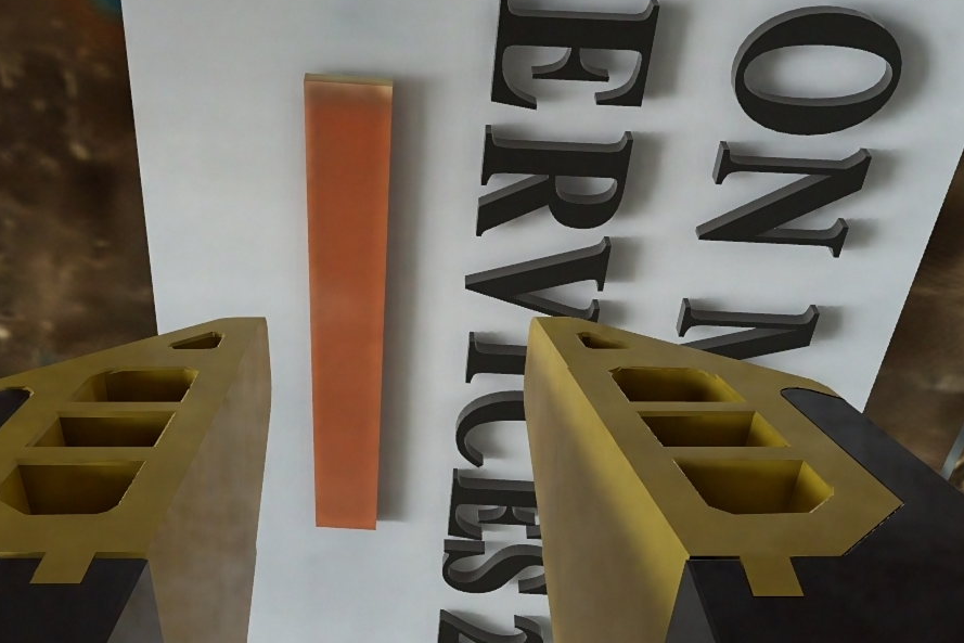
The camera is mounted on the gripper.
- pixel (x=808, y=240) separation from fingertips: 7.8 cm.
